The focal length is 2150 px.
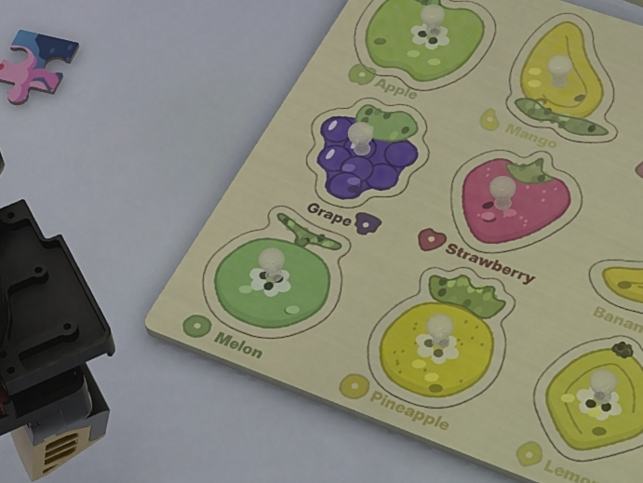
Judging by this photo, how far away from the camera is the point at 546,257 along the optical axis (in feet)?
2.911

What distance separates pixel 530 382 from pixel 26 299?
28.0cm

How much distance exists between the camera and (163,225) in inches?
36.18

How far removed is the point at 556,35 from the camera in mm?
956

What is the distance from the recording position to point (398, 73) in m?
0.950

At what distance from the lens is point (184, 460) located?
2.793ft

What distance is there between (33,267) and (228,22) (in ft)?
1.203

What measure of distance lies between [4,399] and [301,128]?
0.342 meters

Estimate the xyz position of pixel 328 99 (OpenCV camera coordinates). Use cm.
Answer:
(0.3, -6.3, 94.5)

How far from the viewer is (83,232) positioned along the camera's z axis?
920mm

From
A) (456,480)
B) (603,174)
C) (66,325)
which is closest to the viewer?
(66,325)

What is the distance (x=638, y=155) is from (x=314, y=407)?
18.0cm

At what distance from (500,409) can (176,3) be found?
267mm

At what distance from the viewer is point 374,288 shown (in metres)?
0.885

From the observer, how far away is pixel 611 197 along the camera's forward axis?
0.903 metres

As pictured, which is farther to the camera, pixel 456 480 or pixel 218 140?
pixel 218 140

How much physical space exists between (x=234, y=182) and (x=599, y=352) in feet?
0.576

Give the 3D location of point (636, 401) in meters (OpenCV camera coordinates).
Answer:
(0.124, 0.063, 0.844)

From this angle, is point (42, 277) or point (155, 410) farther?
point (155, 410)

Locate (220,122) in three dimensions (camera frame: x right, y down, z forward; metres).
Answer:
(-0.045, -0.053, 0.950)

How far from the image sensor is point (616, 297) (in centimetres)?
87.3

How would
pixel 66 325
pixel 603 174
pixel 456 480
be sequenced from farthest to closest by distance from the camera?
pixel 603 174
pixel 456 480
pixel 66 325

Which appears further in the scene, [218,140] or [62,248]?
[218,140]
